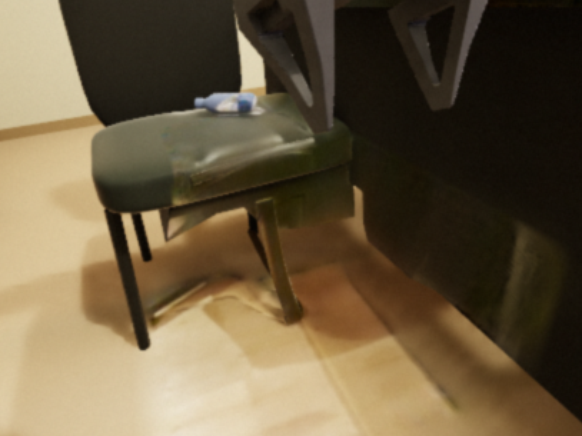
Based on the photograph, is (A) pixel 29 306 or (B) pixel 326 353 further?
(A) pixel 29 306

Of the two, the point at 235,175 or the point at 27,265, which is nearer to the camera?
the point at 235,175

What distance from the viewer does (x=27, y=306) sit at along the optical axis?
123.2 cm

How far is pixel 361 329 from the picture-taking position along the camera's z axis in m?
1.082

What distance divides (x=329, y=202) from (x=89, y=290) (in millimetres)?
802

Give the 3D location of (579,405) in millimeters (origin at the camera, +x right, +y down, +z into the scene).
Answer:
(348, 226, 549)

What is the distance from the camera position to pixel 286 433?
2.774 feet

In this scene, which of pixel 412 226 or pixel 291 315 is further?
pixel 291 315

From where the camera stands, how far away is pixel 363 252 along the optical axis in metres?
1.379

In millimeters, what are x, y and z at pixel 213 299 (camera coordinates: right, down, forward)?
(-223, 233, 1214)

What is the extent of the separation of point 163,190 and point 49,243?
0.996 m

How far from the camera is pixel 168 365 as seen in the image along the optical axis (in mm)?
1009

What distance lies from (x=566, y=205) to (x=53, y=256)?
1.521 meters

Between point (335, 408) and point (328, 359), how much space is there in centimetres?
12.8

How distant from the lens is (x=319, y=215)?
1041 millimetres

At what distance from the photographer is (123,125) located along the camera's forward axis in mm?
1123

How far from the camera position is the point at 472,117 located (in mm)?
598

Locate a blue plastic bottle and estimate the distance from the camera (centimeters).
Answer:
(249,103), 114.7 centimeters
